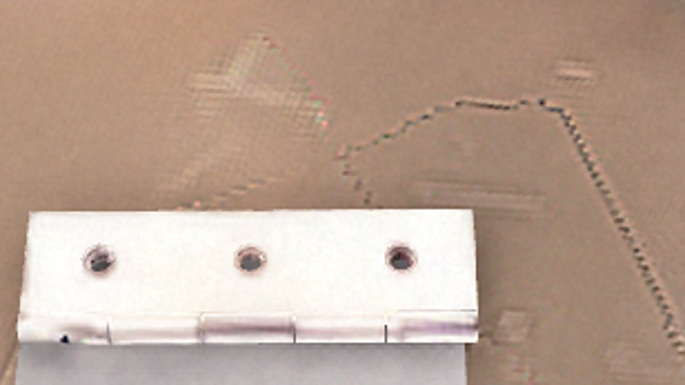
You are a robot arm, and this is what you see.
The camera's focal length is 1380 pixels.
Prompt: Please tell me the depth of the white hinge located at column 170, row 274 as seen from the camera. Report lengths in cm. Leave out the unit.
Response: 17.6

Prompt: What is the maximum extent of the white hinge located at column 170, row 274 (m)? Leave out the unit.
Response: 0.058

